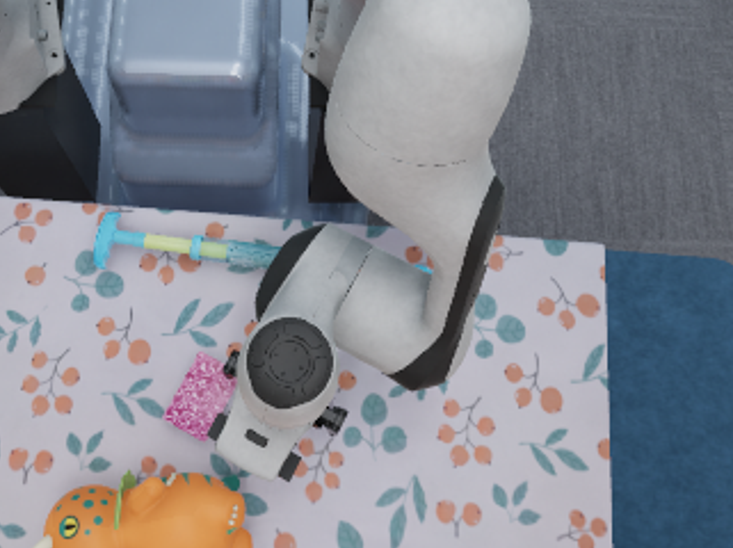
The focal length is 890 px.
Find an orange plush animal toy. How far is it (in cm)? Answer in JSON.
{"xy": [90, 535], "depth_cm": 88.7}
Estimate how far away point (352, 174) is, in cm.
59.0
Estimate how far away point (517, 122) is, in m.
1.962
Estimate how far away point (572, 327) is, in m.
1.058
